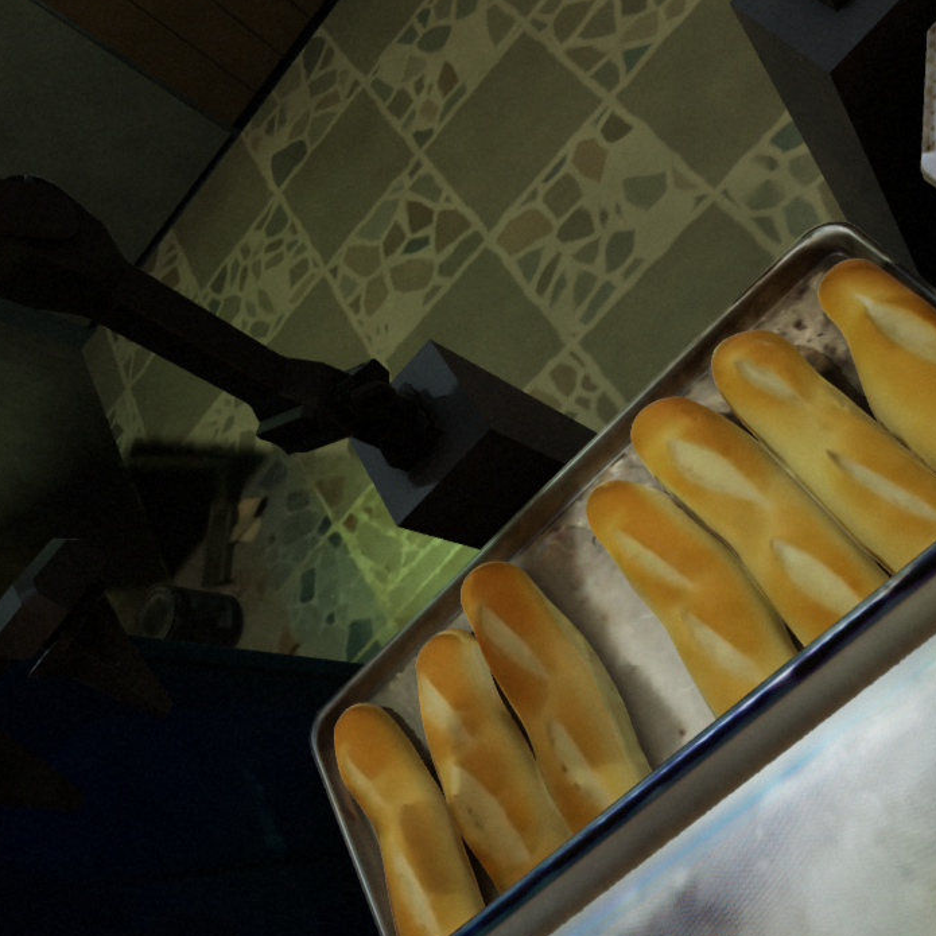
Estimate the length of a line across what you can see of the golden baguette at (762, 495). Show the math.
Physical size ≈ 6.8 cm
Opposite edges: (717, 536), (789, 473)
Size in pixels = √((789 - 717)² + (536 - 473)²) = 96 px
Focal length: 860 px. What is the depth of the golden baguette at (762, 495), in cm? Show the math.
Distance = focal length × physical size / size in pixels = 860 × 6.8 / 96 = 60.9 cm
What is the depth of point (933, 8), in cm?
71.5
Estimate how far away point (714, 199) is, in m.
1.829
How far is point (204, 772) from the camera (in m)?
0.827
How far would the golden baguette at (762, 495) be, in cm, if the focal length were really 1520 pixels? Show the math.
Distance = focal length × physical size / size in pixels = 1520 × 6.8 / 96 = 107.7 cm
